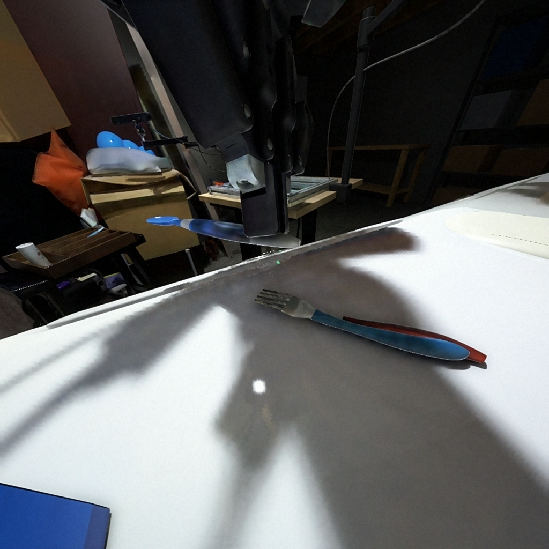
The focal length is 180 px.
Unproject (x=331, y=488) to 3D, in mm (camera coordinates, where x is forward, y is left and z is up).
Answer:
(66, -20, -76)

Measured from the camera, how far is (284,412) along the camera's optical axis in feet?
0.280

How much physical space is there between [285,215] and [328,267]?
89mm

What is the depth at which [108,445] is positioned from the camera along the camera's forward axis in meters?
0.079

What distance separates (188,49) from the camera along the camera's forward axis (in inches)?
2.54

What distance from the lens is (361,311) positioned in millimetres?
134

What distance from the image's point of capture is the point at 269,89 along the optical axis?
0.087 metres

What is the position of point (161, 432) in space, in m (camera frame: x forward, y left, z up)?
(0.082, 0.050, -0.070)

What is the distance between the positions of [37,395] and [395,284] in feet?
0.795

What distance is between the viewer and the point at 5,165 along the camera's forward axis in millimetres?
920

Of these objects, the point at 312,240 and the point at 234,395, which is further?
the point at 312,240

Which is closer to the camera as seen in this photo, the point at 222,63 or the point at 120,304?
the point at 222,63

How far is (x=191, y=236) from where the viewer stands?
1.339m

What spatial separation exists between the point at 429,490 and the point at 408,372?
0.044m

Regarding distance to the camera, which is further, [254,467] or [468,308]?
[468,308]

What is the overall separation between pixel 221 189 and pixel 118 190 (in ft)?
2.387

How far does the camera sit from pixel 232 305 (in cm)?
14.6
